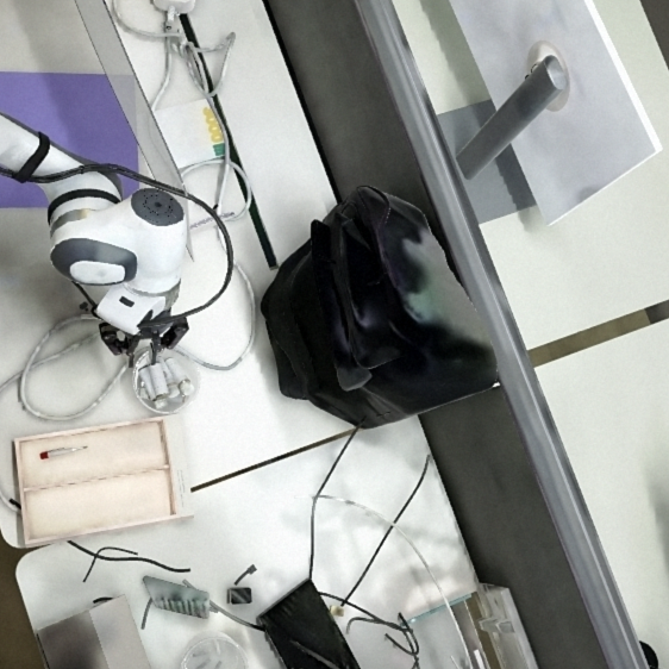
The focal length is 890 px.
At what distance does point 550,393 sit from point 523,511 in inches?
16.77

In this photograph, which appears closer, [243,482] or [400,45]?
[400,45]

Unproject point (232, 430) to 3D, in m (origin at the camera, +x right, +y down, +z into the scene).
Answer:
(-0.184, 0.173, 1.606)

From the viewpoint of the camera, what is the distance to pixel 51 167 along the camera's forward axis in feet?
3.892

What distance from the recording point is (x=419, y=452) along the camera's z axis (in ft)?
5.487

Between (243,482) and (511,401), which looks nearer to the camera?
(511,401)

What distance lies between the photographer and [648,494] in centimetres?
175.5

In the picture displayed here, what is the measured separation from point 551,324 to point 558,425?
0.202m

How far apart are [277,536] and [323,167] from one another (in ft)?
2.321

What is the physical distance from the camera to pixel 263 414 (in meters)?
1.623

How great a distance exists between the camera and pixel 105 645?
144.5cm

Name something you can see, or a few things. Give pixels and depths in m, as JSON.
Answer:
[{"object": "wooden tray", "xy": [69, 488], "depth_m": 1.516}, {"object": "grey block", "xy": [161, 594], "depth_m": 1.519}, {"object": "transparent screen", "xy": [117, 72], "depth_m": 1.491}, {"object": "black backpack", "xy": [356, 307], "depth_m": 1.263}]

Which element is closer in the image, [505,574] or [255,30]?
[505,574]

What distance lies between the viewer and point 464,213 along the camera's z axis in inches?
52.82

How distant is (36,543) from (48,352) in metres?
0.329

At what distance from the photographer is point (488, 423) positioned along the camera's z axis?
139.9 centimetres

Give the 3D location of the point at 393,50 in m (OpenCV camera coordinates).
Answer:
(0.090, -0.434, 1.367)

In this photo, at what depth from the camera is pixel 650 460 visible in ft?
5.807
